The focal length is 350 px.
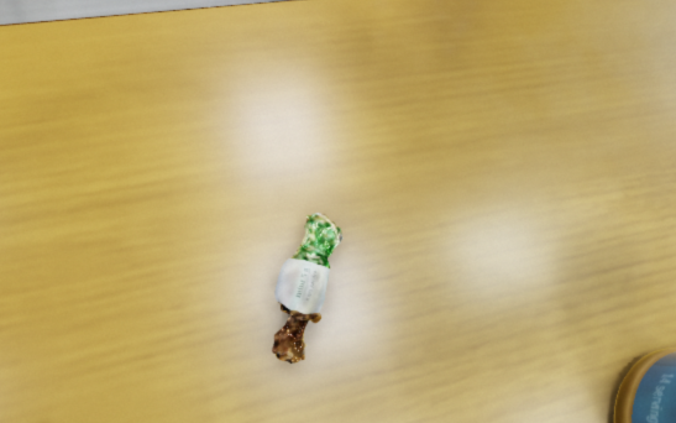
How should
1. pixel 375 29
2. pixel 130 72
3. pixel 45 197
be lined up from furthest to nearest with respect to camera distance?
pixel 375 29 → pixel 130 72 → pixel 45 197

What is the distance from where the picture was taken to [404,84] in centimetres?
19.7

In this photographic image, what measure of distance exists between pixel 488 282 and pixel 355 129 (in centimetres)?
10.0

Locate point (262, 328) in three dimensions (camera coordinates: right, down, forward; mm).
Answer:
(-31, 50, 146)

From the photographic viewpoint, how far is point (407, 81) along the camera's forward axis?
0.198 m

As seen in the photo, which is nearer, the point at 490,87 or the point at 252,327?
the point at 252,327

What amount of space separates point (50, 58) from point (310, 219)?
15.5 centimetres

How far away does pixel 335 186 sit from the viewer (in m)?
0.172

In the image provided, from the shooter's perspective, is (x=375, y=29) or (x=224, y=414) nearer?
(x=224, y=414)

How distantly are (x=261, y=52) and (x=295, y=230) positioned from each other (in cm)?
10.2

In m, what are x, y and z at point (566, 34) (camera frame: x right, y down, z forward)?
(0.142, -0.109, 0.220)

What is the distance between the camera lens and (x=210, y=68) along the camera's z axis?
0.192 metres

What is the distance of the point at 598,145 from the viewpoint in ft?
0.627

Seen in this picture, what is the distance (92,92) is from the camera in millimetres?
183

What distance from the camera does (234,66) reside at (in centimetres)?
19.4

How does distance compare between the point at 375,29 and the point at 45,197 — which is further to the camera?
the point at 375,29

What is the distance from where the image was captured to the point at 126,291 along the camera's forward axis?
14.9 cm

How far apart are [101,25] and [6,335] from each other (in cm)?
15.6

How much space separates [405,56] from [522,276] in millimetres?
135

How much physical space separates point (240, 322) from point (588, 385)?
15.5 cm

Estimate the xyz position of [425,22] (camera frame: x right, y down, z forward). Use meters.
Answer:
(0.053, -0.110, 0.215)

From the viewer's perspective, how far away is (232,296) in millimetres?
150

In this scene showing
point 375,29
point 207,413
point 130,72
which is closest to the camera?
point 207,413
